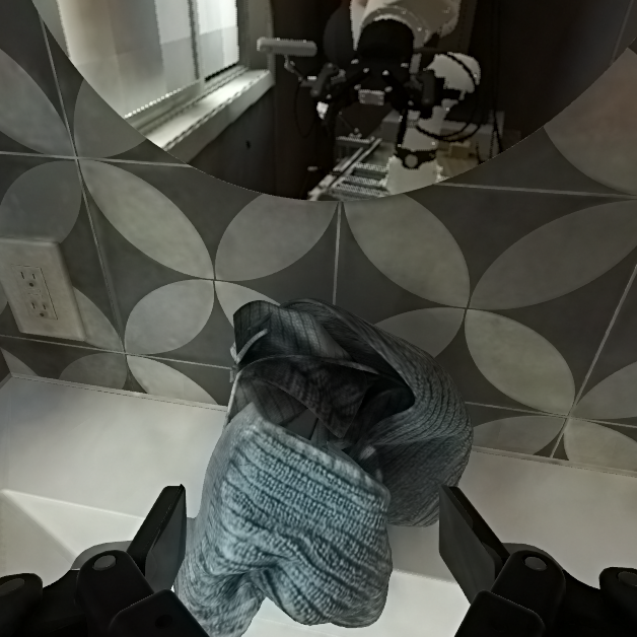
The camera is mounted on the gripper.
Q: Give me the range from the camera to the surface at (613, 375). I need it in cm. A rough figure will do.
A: ~41 cm
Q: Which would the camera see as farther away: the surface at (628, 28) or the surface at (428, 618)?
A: the surface at (428, 618)
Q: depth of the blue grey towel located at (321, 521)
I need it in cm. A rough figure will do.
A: ~25 cm
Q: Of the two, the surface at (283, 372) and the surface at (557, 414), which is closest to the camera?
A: the surface at (283, 372)
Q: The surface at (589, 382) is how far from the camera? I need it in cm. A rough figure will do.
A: ~42 cm
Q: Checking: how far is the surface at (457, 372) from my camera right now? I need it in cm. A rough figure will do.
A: ~43 cm
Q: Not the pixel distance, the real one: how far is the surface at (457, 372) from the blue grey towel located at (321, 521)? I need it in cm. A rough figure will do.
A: ~23 cm
